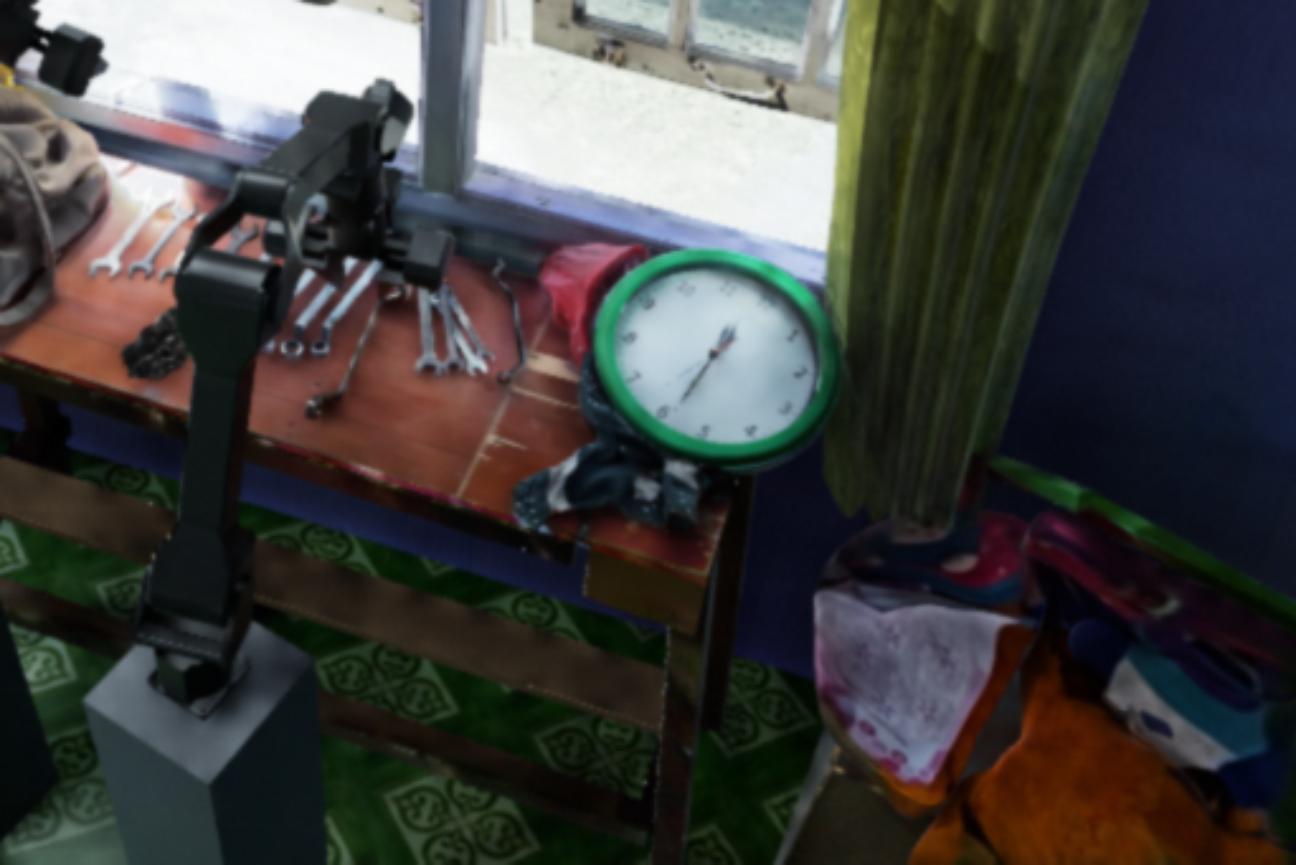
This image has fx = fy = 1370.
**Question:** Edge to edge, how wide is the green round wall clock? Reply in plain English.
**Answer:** To fit around the green round wall clock, the fingers should spread 0.27 m.

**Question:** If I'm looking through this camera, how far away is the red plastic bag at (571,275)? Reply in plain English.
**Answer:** Relative to the camera, the red plastic bag at (571,275) sits at a depth of 1.53 m.

